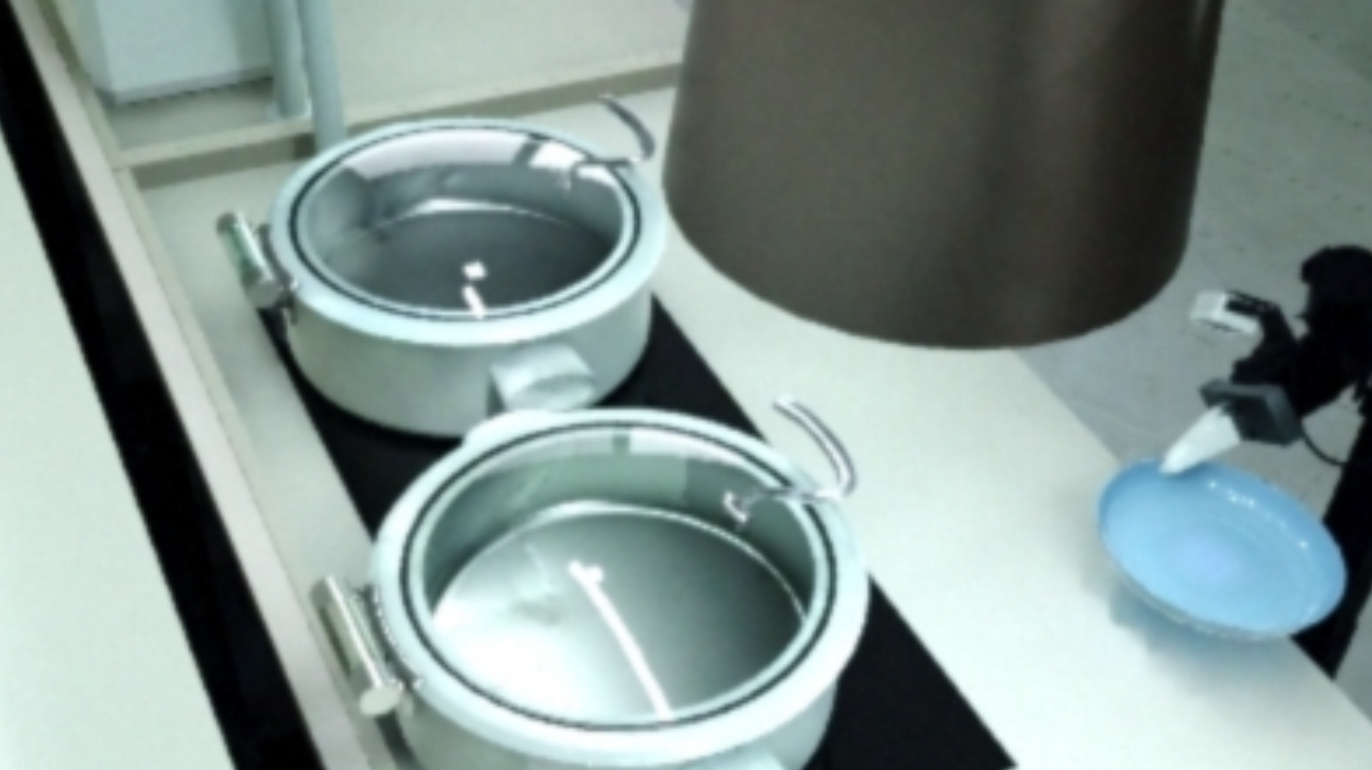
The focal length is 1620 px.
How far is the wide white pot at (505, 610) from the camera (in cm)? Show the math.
True size ≈ 34.8 cm
Edges: (329, 643), (863, 615)
Apparent size = √((863 - 329)² + (643 - 615)²) = 535 px
Distance from the camera = focal length · true size / apparent size = 1620 · 34.8 / 535 = 105.4 cm
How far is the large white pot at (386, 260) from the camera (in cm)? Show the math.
True size ≈ 34.2 cm
Edges: (250, 304), (664, 248)
Apparent size = √((664 - 250)² + (304 - 248)²) = 418 px
Distance from the camera = focal length · true size / apparent size = 1620 · 34.2 / 418 = 132.5 cm
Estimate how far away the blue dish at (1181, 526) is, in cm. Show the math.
True size ≈ 19.5 cm
Edges: (1098, 500), (1340, 597)
Apparent size = √((1340 - 1098)² + (597 - 500)²) = 261 px
Distance from the camera = focal length · true size / apparent size = 1620 · 19.5 / 261 = 121.0 cm
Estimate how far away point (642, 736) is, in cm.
100.1
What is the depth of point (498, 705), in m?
1.010
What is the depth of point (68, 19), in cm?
170.6
